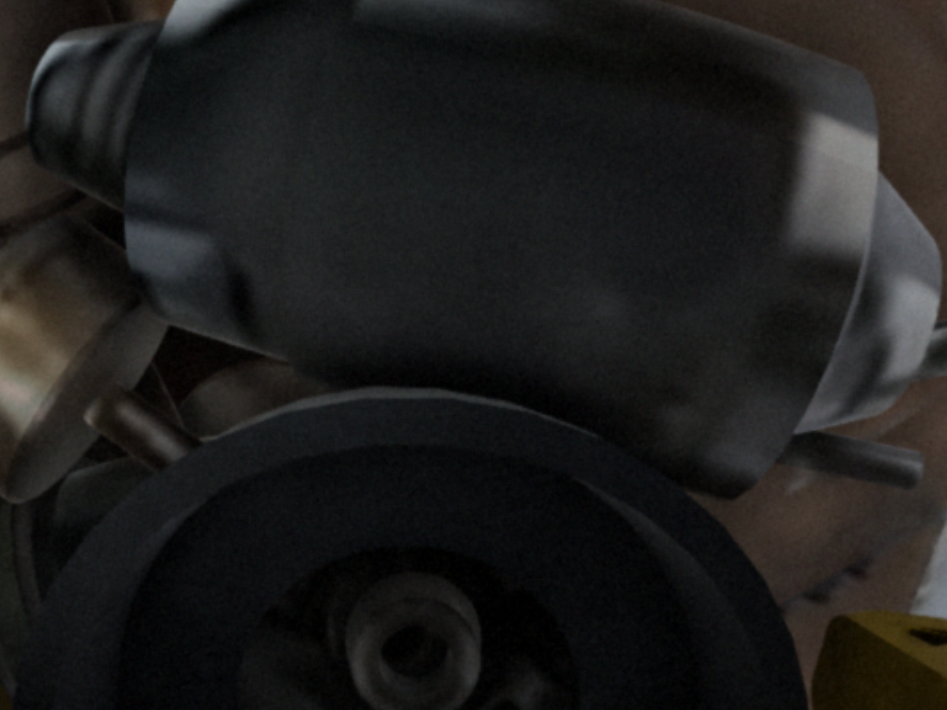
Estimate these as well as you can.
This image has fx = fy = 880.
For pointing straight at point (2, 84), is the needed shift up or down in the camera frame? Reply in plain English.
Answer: Shift up.
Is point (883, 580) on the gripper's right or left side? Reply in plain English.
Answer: For point (883, 580), it's right.
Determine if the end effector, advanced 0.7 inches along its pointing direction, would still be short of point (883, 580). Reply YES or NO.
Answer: YES.
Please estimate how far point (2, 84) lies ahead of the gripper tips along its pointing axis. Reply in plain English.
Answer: Point (2, 84): 1.5 inches.
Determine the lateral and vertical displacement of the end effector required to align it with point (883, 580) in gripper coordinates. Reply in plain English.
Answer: Move the gripper 3.5 inches right and 0.9 inches down.
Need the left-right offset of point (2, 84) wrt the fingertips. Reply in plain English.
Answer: I'd say 1.9 inches left.
